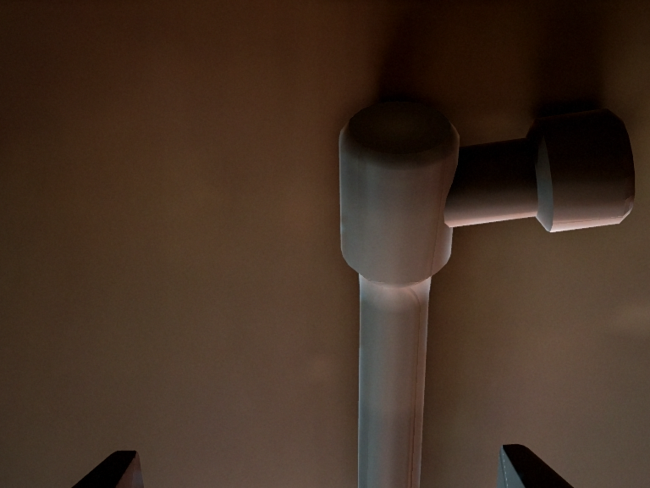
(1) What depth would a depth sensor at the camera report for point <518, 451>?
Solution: ~10.8 centimetres.
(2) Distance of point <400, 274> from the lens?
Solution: ~12.4 centimetres.
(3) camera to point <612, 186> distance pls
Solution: ~11.6 centimetres.
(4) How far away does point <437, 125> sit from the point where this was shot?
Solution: ~11.9 centimetres.
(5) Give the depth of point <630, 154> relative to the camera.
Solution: ~11.6 centimetres.
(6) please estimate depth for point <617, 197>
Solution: ~11.6 centimetres.
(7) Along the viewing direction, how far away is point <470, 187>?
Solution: ~11.9 centimetres.
